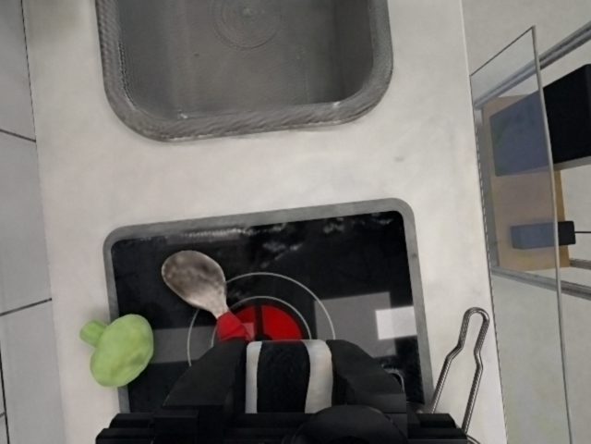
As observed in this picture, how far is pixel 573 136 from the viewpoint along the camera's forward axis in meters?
0.558

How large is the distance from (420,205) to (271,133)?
0.105 metres

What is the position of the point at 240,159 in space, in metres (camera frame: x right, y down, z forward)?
(-0.035, -0.039, 0.190)

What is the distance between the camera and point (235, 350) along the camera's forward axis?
0.114 m

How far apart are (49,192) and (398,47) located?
239 millimetres

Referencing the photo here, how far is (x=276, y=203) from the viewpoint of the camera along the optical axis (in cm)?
19.0

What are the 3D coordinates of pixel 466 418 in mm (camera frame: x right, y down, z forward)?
(90, 103, 158)

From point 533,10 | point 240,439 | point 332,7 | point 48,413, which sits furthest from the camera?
point 533,10

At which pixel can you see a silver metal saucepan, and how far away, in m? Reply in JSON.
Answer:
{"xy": [430, 410], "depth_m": 0.158}

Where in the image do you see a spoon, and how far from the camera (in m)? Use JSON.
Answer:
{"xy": [195, 284], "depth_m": 0.185}

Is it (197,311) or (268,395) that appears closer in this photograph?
(268,395)

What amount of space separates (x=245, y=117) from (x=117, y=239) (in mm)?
108

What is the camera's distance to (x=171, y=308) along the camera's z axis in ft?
0.609

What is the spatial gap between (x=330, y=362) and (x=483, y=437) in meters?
0.162

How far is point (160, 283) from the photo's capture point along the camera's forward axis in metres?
0.186

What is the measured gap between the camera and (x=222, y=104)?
257mm

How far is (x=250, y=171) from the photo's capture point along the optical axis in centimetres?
19.0

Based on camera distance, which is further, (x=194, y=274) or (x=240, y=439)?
(x=194, y=274)

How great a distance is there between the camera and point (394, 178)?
0.626 ft

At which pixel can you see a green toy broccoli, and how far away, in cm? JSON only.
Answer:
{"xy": [110, 342], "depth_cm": 15.7}
